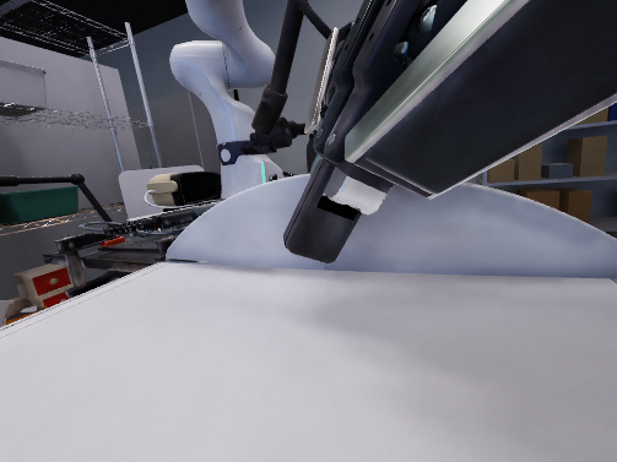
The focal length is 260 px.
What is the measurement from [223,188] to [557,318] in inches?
27.48

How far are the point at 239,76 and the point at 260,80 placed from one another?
53 mm

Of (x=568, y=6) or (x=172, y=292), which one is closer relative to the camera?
(x=568, y=6)

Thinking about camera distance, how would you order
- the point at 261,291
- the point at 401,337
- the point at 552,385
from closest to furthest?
the point at 552,385
the point at 401,337
the point at 261,291

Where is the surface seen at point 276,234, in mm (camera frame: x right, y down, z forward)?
(-17, 1, 151)

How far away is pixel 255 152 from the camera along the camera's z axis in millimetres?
263

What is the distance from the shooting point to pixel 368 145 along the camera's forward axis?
6.0 centimetres

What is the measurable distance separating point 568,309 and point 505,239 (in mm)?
32

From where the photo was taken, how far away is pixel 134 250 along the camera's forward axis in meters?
0.507

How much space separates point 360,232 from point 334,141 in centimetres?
6.1

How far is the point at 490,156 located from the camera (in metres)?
0.057

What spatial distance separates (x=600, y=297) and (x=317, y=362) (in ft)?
0.323

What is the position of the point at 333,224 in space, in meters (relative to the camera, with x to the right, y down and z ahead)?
(0.010, -0.003, 0.099)

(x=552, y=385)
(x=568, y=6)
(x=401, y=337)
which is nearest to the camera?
(x=568, y=6)

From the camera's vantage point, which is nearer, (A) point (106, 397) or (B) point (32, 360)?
(A) point (106, 397)

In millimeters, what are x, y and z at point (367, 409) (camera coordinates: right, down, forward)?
(14, 41, 63)

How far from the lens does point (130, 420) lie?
0.071 m

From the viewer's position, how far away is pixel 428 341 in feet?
0.263

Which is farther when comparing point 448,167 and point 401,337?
point 401,337

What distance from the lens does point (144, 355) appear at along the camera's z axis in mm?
95

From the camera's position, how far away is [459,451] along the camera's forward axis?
52mm

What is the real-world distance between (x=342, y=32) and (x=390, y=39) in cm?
6.8

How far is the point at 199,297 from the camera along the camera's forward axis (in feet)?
0.433
